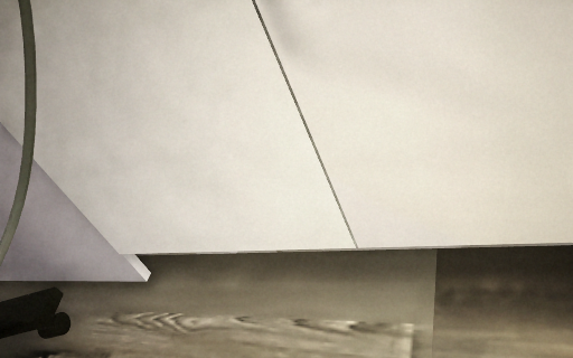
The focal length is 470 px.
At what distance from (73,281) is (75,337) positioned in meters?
0.157

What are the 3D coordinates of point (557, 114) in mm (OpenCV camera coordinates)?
(238, -56, 411)

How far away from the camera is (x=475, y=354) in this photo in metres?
0.562

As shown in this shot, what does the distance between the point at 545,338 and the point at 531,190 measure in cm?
19.5

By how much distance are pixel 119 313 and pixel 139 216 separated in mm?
246

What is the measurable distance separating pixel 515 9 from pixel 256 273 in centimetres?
56.5

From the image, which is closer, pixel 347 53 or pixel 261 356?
pixel 347 53

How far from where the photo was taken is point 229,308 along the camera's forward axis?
75.5 cm

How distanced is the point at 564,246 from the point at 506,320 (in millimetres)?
137

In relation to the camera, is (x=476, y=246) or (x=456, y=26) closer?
(x=456, y=26)

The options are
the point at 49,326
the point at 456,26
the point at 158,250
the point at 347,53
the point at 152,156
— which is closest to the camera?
the point at 456,26

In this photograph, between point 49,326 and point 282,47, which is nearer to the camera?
point 282,47

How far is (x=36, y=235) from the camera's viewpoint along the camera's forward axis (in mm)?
840

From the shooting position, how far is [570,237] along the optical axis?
1.661ft

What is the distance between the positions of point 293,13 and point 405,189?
0.751ft

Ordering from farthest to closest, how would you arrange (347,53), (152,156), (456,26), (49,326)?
(49,326) → (152,156) → (347,53) → (456,26)

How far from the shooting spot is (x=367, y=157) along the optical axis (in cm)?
50.2

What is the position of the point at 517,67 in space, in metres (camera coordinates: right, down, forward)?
(0.193, -0.093, 0.391)

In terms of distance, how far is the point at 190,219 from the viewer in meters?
0.670

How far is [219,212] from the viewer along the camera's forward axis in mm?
639

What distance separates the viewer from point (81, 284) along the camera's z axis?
94.3 cm

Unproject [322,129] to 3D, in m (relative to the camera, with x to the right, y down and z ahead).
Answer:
(0.038, -0.052, 0.491)

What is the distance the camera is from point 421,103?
439 millimetres
